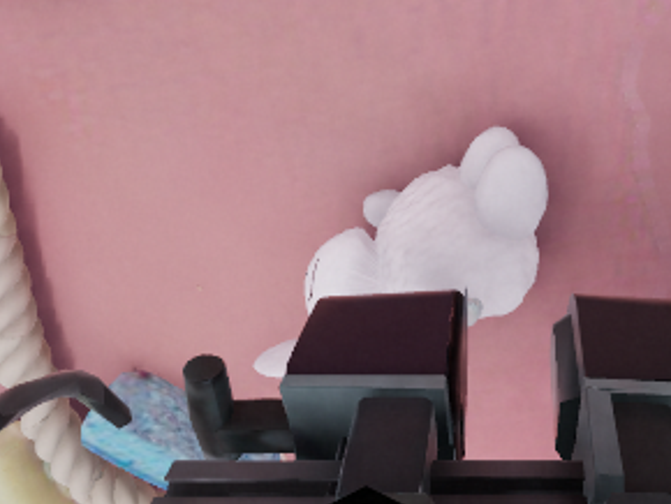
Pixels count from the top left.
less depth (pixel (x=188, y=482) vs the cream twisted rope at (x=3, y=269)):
pixel (x=188, y=482)
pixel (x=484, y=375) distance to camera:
8.7in
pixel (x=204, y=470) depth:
4.2in
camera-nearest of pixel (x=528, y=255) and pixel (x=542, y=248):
pixel (x=528, y=255)
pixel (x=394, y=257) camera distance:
6.8in
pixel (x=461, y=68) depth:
7.0in
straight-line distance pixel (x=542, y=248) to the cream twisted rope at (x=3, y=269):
6.8in
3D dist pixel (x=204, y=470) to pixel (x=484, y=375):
5.2in
